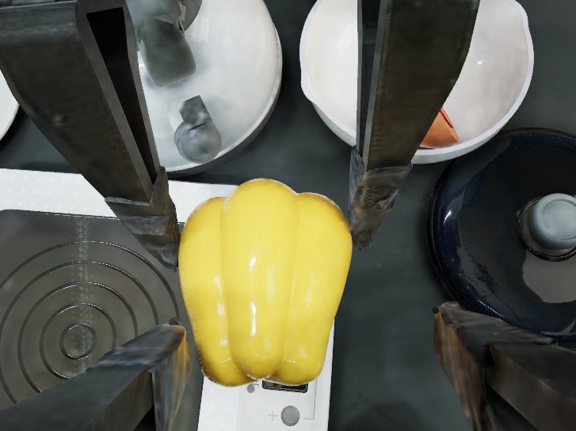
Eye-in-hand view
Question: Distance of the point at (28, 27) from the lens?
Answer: 12.6 centimetres

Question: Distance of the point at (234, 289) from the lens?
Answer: 15.3 centimetres

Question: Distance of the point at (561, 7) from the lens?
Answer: 34.9 centimetres

